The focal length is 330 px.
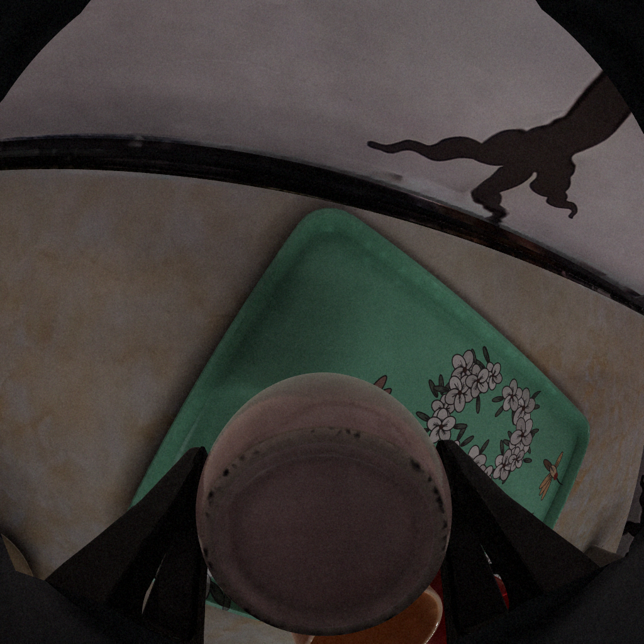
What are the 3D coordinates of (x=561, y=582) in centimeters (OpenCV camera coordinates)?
(4.5, 4.9, 3.6)

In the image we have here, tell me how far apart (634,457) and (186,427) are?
0.73 m

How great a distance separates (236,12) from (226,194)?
0.13 m

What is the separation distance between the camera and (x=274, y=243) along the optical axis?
0.754 feet

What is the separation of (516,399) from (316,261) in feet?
0.77

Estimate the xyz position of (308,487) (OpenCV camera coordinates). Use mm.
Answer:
(-3, 33, 59)

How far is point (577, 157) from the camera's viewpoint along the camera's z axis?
19.9 cm

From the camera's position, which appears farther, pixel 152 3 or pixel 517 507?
pixel 152 3

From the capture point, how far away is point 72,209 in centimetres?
18.7

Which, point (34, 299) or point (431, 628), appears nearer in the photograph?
point (431, 628)

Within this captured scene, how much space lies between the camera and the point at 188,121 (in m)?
0.21

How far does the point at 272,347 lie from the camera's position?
0.22m

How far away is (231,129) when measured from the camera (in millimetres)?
229

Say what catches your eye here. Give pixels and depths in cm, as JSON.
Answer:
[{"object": "pink mug", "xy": [298, 472], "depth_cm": 6.0}]

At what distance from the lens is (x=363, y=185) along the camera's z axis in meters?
0.27

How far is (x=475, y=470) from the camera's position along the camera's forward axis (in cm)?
7.9

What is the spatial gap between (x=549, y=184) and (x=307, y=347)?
0.28 metres
